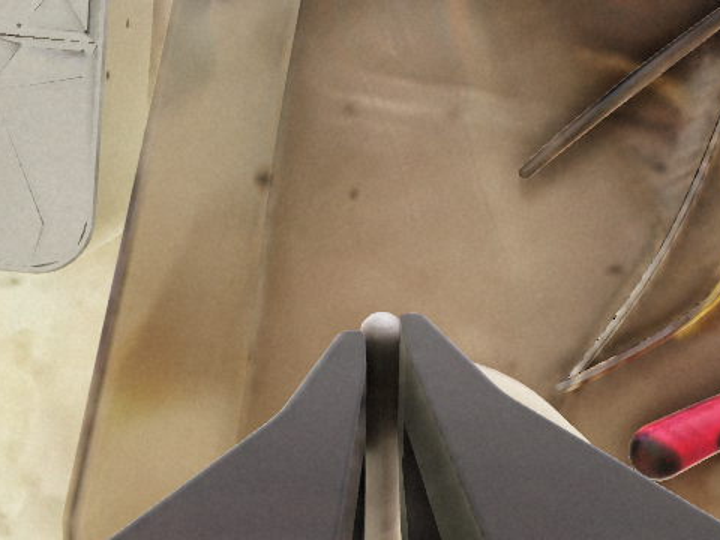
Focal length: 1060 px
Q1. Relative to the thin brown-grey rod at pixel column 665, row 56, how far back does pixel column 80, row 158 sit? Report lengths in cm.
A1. About 52.5 cm

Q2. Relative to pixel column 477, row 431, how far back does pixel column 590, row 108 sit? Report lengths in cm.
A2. About 23.6 cm

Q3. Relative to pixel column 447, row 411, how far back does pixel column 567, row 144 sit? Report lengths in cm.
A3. About 23.3 cm

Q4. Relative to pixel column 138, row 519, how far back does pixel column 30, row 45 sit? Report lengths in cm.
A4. About 75.3 cm

